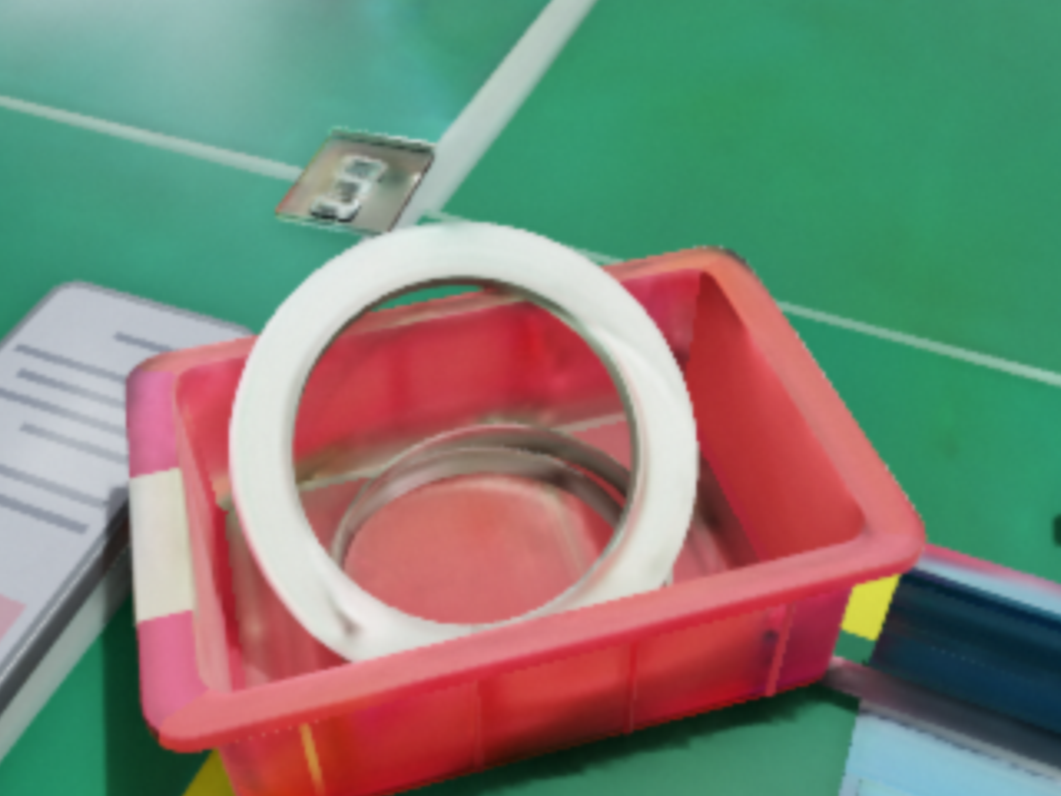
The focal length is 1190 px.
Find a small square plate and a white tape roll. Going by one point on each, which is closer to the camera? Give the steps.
Small square plate: at (353, 180), depth ≈ 39.9 cm
White tape roll: at (310, 326), depth ≈ 26.7 cm
Comparison: 26.7 < 39.9
Closer to the camera: white tape roll
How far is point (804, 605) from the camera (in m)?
0.24
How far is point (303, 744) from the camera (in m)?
0.22
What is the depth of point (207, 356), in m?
0.27
